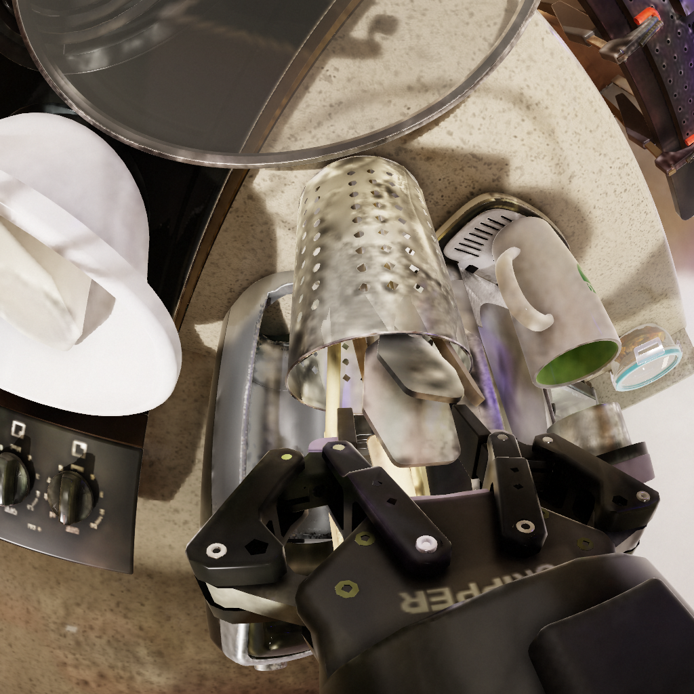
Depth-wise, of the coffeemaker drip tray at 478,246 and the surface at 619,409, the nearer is the surface at 619,409.
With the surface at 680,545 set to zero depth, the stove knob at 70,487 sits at -16 centimetres.
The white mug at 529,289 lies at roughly 26 centimetres from the camera.
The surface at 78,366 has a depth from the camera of 24 centimetres.
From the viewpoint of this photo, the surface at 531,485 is 8 centimetres away.
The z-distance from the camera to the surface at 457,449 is 13 centimetres.
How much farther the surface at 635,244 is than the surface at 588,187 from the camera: 6 centimetres.
